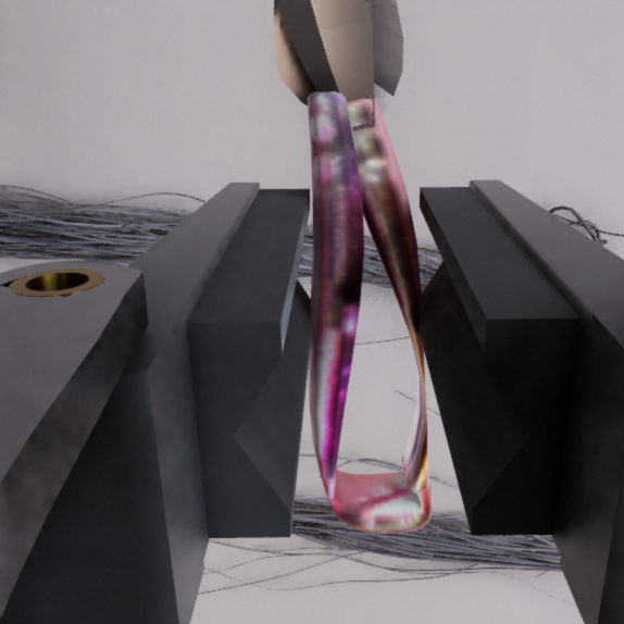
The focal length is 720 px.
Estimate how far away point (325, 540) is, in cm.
24.8
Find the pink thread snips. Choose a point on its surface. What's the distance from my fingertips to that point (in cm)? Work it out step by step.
Where the fingertips would meet: at (365, 259), depth ≈ 11.1 cm
Pink thread snips: at (334, 63), depth ≈ 9.6 cm
Forward = object depth − fingertip depth = 9.6 − 11.1 = -1.5 cm
Right of the fingertips ≈ -0.4 cm
Down from the fingertips ≈ -2.4 cm
Straight-line distance = √(forward² + right² + down²) = √((-1.5)² + (-0.4)² + (-2.4)²) = 2.9 cm
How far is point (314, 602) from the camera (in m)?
0.26
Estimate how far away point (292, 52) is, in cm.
9.7
